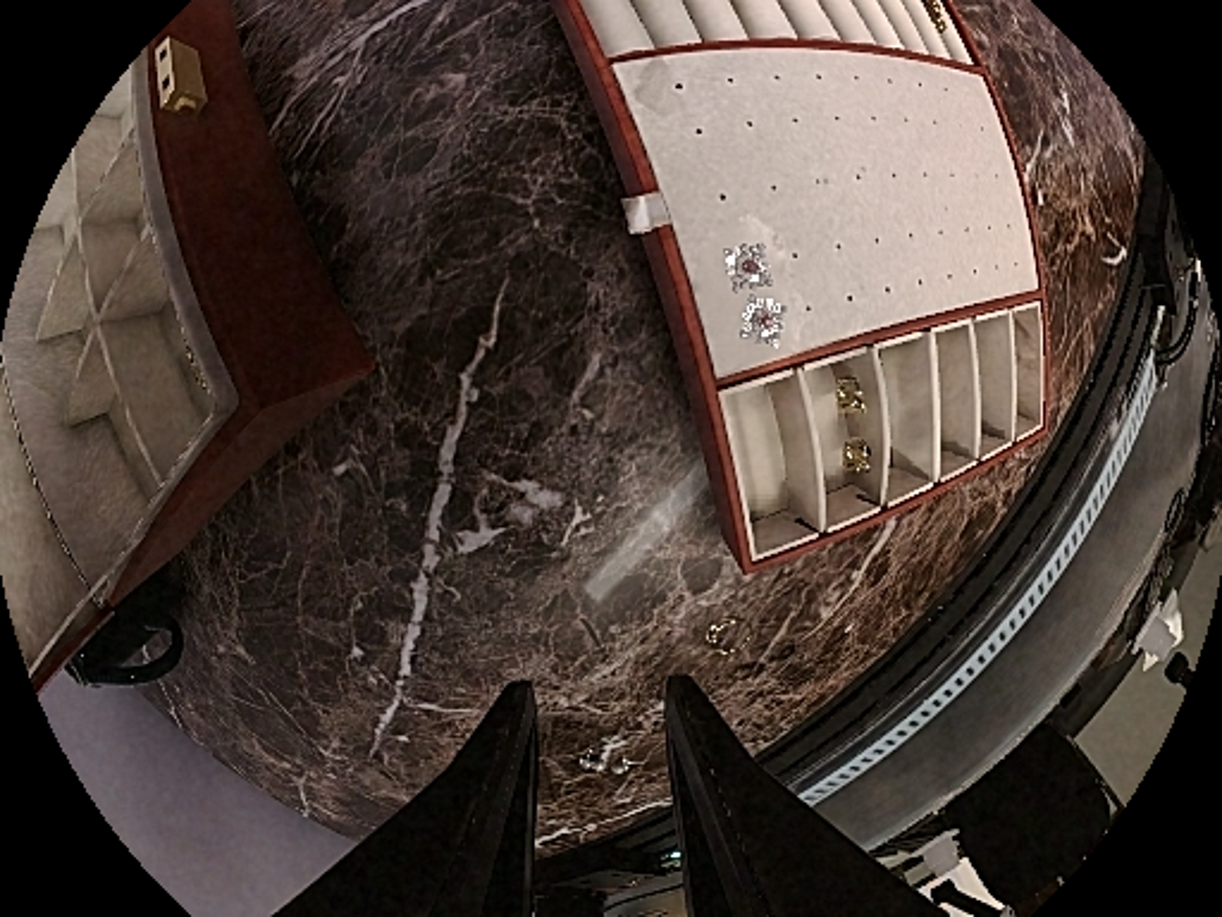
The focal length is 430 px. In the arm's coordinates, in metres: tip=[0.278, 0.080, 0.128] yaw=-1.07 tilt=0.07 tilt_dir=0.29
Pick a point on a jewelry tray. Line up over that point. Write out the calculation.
Jewelry tray: at (886, 208)
Spot straight below the gripper: (594, 560)
Gap right in the picture ≈ 0.086 m
Gap up in the picture ≈ 0.119 m
Picture right, in the arm's axes = (cos(yaw), sin(yaw)) = (cos(-1.07), sin(-1.07)) = (0.480, -0.877)
Picture up, in the arm's axes = (-sin(yaw), cos(yaw)) = (0.877, 0.480)
Move = gap right · picture right + gap up · picture up = 0.086 · (0.480, -0.877) + 0.119 · (0.877, 0.480) = (0.146, -0.018) m
Target = tip + move = (0.278, 0.080) + (0.146, -0.018) = (0.424, 0.062) m
Distance to move = √(0.146² + (-0.018)²) = 0.147 m
Lined up already (within 0.02 m)? 0.147 ≥ 0.02, so no
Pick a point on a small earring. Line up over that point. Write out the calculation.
Small earring: at (750, 268)
Spot straight below the gripper: (594, 560)
Gap right in the picture ≈ 0.041 m
Gap up in the picture ≈ 0.095 m
Picture right, in the arm's axes = (cos(yaw), sin(yaw)) = (cos(-1.07), sin(-1.07)) = (0.480, -0.877)
Picture up, in the arm's axes = (-sin(yaw), cos(yaw)) = (0.877, 0.480)
Move = gap right · picture right + gap up · picture up = 0.041 · (0.480, -0.877) + 0.095 · (0.877, 0.480) = (0.103, 0.010) m
Target = tip + move = (0.278, 0.080) + (0.103, 0.010) = (0.381, 0.090) m
Distance to move = √(0.103² + 0.010²) = 0.103 m
Lined up already (within 0.02 m)? 0.103 ≥ 0.02, so no
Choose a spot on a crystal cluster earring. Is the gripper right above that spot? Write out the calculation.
Crystal cluster earring: at (764, 306)
Spot straight below the gripper: (594, 560)
Gap right in the picture ≈ 0.045 m
Gap up in the picture ≈ 0.086 m
Picture right, in the arm's axes = (cos(yaw), sin(yaw)) = (cos(-1.07), sin(-1.07)) = (0.480, -0.877)
Picture up, in the arm's axes = (-sin(yaw), cos(yaw)) = (0.877, 0.480)
Move = gap right · picture right + gap up · picture up = 0.045 · (0.480, -0.877) + 0.086 · (0.877, 0.480) = (0.097, 0.002) m
Target = tip + move = (0.278, 0.080) + (0.097, 0.002) = (0.375, 0.082) m
Distance to move = √(0.097² + 0.002²) = 0.097 m
Lined up (within 0.02 m)? 0.097 ≥ 0.02, so no
